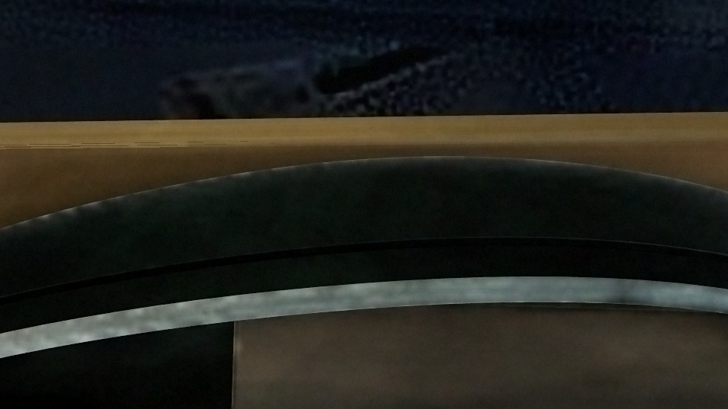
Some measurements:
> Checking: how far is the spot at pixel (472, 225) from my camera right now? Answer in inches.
about 4.9 inches
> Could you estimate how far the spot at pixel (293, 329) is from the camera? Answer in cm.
about 14.3 centimeters
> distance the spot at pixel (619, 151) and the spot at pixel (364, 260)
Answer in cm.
about 6.2 centimeters
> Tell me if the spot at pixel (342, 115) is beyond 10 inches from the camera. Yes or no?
yes
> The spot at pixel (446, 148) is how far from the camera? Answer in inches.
about 6.7 inches
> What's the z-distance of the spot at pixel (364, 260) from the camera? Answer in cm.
about 12.3 centimeters
